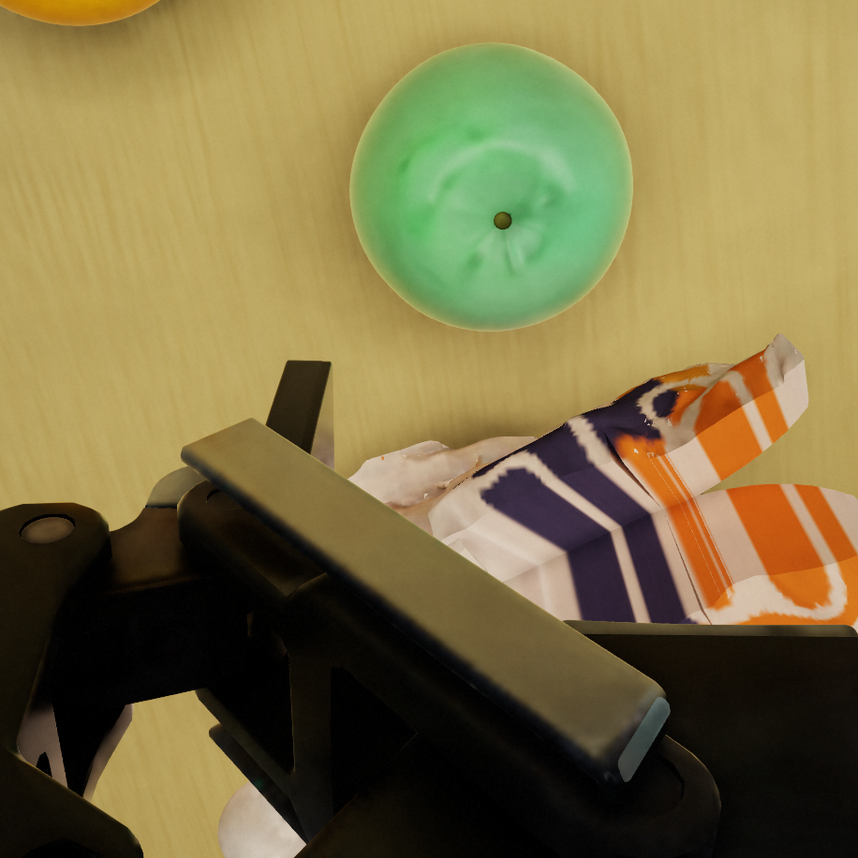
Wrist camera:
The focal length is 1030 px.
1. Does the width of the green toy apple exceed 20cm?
No.
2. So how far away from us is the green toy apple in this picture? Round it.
Approximately 25cm.
